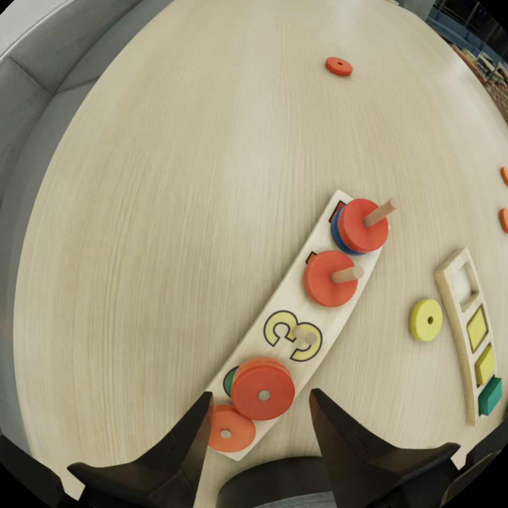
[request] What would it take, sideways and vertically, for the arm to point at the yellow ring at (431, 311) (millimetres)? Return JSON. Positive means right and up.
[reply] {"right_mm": 147, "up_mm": 15}
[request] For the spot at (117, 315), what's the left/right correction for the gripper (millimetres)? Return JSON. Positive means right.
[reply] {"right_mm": -106}
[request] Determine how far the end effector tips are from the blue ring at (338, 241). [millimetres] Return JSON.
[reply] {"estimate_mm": 108}
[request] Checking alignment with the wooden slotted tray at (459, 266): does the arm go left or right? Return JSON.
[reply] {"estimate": "right"}
